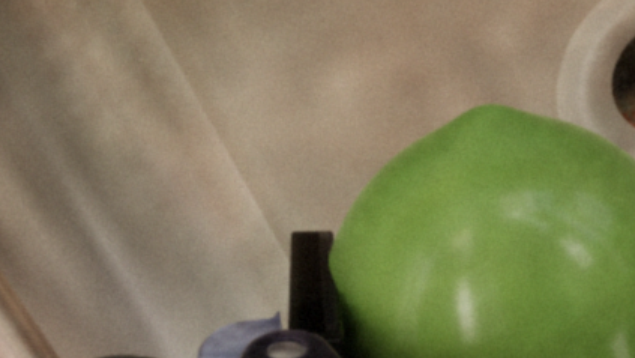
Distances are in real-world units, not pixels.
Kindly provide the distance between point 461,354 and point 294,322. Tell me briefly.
Roughly 0.022 m in a straight line.
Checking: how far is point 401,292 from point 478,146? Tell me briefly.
Roughly 0.023 m.
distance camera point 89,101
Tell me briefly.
Approximately 0.343 m.
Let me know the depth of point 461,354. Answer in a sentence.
Its depth is about 0.128 m.
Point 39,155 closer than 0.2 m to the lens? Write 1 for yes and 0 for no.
0
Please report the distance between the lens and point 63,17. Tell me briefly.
Maybe 0.338 m.
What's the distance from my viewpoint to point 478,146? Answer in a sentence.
Point 478,146 sits about 0.136 m away.
